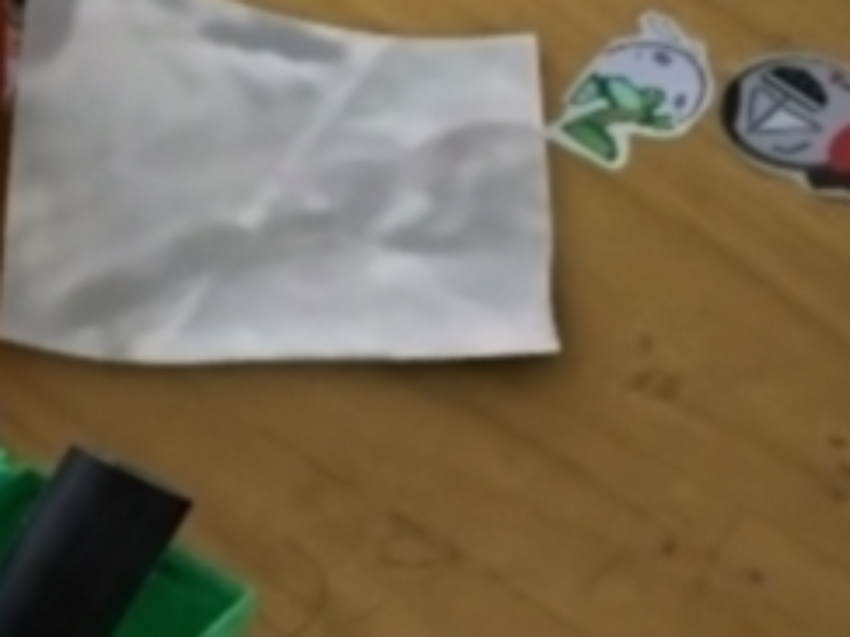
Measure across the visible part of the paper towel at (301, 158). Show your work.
True span ≈ 15.6 cm
Endpoints: (11, 135), (549, 179)
Span in pixels = √((549 - 11)² + (179 - 135)²) = 540 px
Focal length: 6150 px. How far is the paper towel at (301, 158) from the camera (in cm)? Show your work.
Distance = focal length · true span / span in pixels = 6150 · 15.6 / 540 = 177.7 cm
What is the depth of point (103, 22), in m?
1.80
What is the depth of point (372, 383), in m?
1.71
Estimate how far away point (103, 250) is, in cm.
174.1
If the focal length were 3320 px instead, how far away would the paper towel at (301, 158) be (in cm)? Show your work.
Distance = focal length · true span / span in pixels = 3320 · 15.6 / 540 = 95.9 cm
